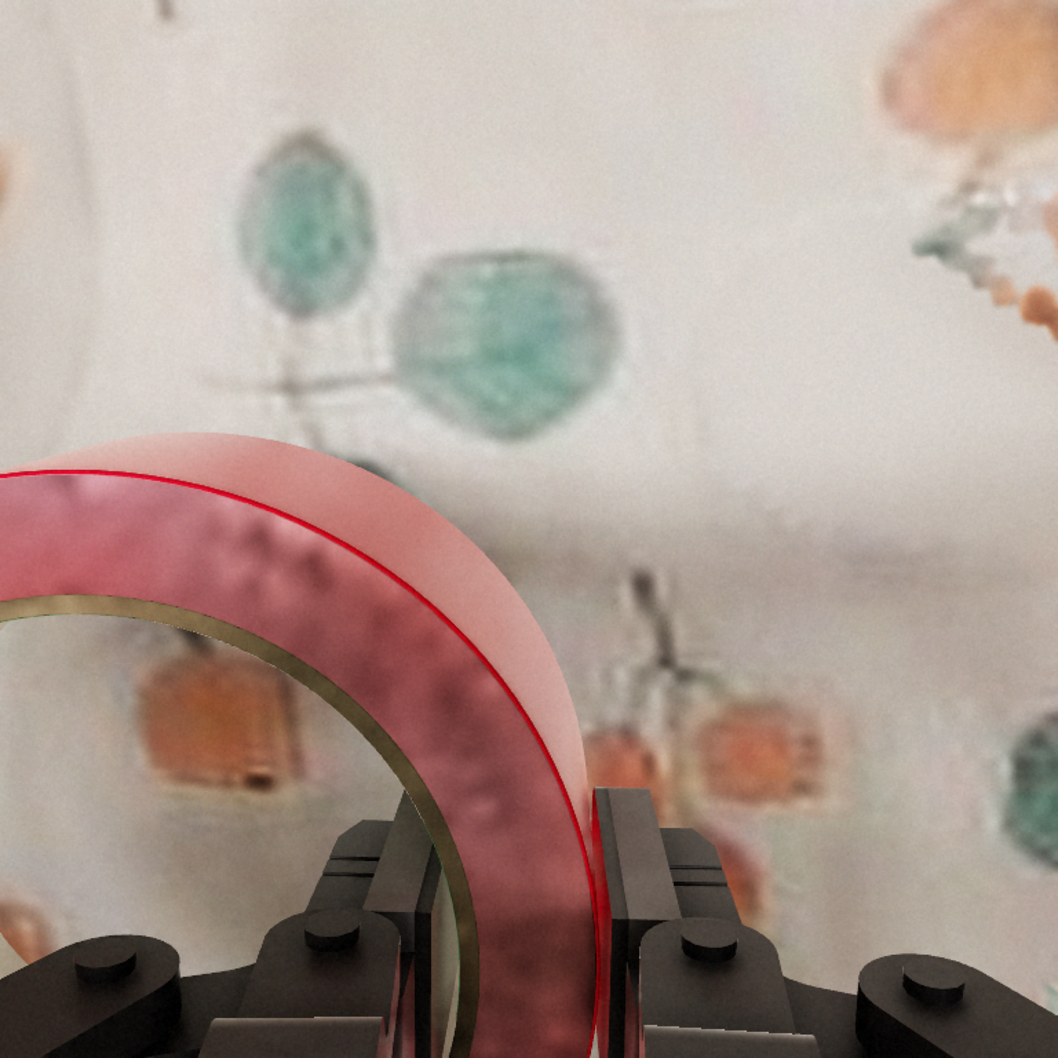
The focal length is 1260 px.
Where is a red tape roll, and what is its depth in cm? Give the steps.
Location: (412, 666)
Edges: (90, 445), (599, 936)
Span in the image = √((599 − 90)² + (936 − 445)²) = 707 px
Real span ≈ 7.2 cm
Depth = focal length × real span / span in the image = 1260 × 7.2 / 707 = 12.8 cm
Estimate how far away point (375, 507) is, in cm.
14.4
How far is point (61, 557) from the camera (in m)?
0.12
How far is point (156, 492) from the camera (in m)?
0.12
